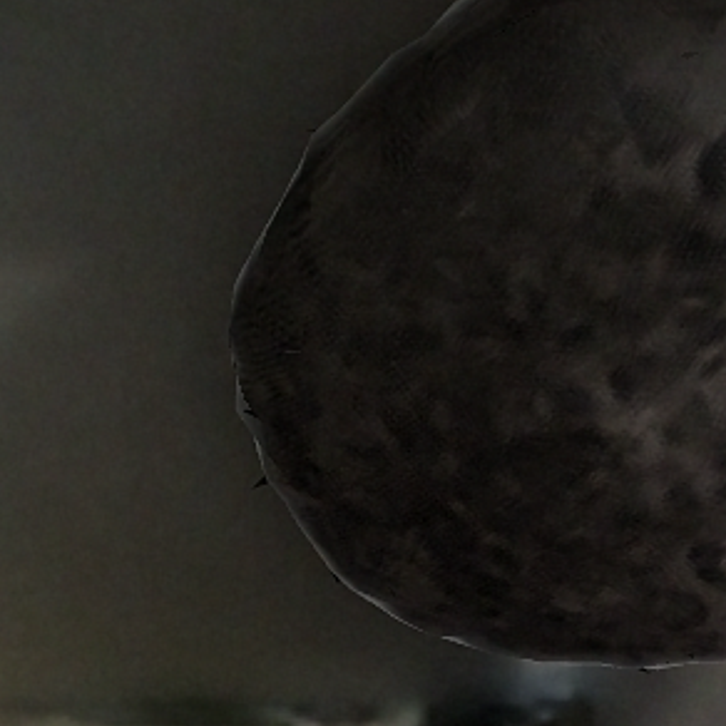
Point (493, 284) has a depth from the camera of 12.3 inches.
Along the camera's viewing axis, point (588, 578) is 14.0 inches out.
Between point (463, 555) and point (635, 48), the one more in the foreground is point (635, 48).
Point (463, 555) and point (538, 376) sit about 2.3 inches from each other.
The distance between the lens and point (538, 376) is 12.7 inches.
From where the picture was taken, point (416, 237) is about 12.0 inches away.
In camera coordinates, point (399, 523) has a depth of 13.6 inches.
